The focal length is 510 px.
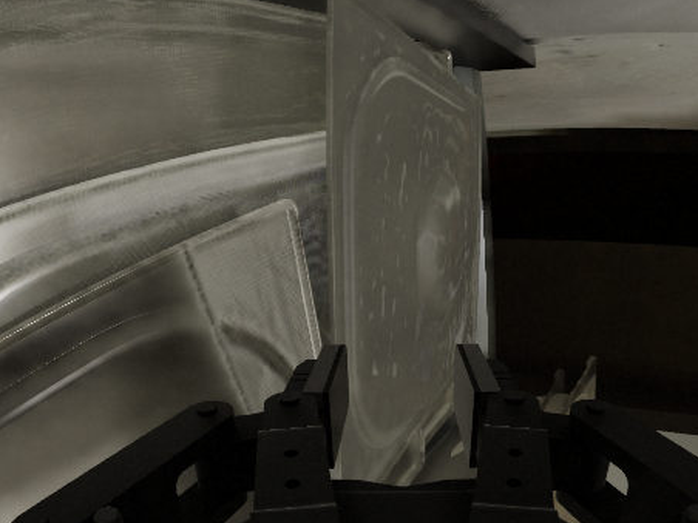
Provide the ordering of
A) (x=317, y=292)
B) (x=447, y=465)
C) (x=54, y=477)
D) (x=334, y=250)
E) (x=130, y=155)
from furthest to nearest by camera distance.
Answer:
1. (x=447, y=465)
2. (x=317, y=292)
3. (x=334, y=250)
4. (x=130, y=155)
5. (x=54, y=477)

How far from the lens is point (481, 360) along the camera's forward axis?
0.13 meters

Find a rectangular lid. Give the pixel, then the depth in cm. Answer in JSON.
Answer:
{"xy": [376, 147], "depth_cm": 24.3}

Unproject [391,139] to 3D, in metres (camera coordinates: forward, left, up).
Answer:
(0.261, -0.022, 0.065)

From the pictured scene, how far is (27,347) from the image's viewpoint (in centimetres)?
11.8

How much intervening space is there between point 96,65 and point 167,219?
60 millimetres

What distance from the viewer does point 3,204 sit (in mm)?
129

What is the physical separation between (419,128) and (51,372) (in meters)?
0.24

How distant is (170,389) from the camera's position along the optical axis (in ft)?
0.51

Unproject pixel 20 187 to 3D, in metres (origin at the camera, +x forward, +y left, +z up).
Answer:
(0.133, 0.101, 0.026)

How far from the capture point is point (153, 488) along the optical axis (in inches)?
3.25

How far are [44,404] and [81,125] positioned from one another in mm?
89

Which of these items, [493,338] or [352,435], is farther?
[493,338]

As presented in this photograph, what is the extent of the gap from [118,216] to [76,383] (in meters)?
0.05

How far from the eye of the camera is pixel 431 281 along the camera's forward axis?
1.050 feet

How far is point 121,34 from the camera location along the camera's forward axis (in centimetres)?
15.6

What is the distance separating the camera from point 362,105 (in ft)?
0.74

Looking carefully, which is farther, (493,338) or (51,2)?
(493,338)
